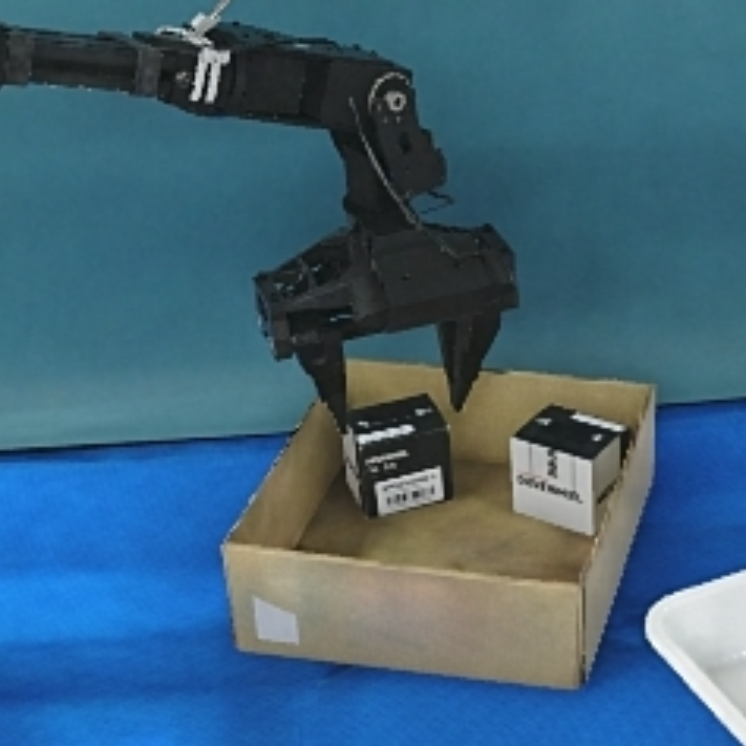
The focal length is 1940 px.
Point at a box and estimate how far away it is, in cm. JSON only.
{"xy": [404, 454], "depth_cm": 120.5}
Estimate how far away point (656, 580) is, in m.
1.15
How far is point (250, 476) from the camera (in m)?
1.28
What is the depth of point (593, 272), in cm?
127.8
